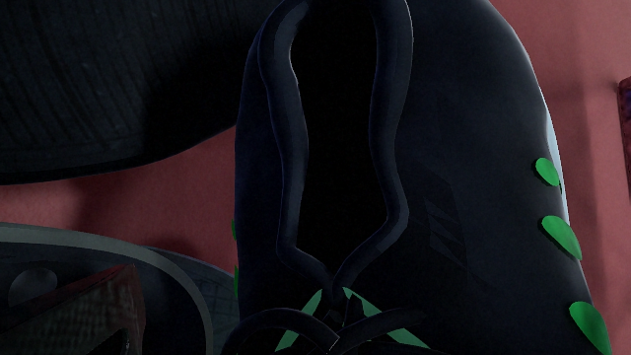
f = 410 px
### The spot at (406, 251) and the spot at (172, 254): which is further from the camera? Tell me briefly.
The spot at (172, 254) is further away.

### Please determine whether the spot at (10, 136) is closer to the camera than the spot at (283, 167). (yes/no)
No.

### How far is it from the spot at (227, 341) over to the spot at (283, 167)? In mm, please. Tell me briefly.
They're about 37 mm apart.

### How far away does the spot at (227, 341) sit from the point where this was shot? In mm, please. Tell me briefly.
Depth: 82 mm.

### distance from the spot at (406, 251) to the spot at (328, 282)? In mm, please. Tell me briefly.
Estimated: 14 mm.

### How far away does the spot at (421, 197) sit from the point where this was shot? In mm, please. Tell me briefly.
About 71 mm from the camera.

